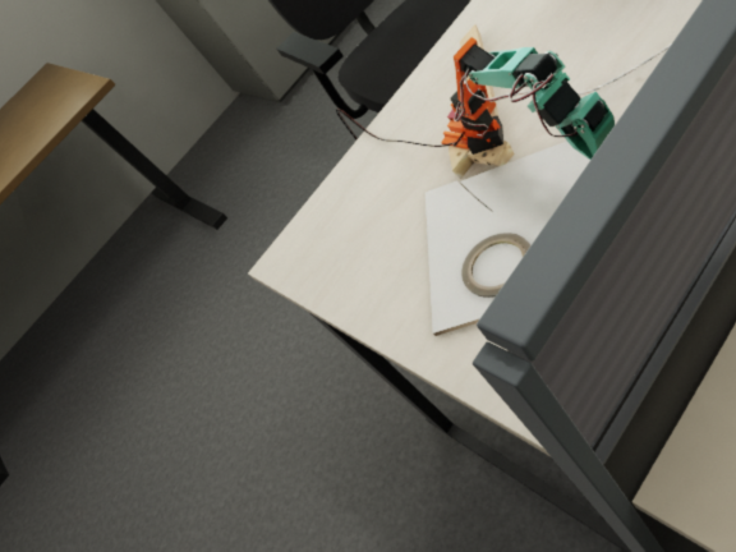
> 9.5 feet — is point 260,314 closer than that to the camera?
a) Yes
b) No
a
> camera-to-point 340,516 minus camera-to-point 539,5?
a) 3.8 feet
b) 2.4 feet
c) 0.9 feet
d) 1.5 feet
d
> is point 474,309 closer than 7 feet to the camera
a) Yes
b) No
a
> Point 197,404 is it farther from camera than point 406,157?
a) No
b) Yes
b
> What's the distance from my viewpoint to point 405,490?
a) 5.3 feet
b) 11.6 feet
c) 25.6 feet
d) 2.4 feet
a
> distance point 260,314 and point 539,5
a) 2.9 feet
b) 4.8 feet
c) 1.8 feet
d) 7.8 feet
b
